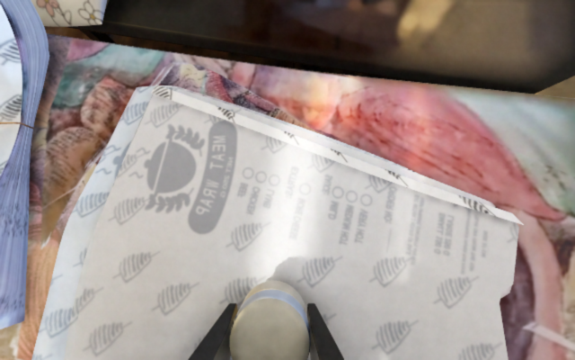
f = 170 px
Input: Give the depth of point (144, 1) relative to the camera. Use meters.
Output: 0.625 m
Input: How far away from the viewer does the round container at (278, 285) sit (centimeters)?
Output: 9.7 cm
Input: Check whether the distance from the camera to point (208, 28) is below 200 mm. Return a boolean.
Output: false
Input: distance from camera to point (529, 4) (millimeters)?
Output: 585 mm
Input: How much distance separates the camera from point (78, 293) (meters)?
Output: 0.113 m
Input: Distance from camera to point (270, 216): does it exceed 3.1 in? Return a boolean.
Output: true
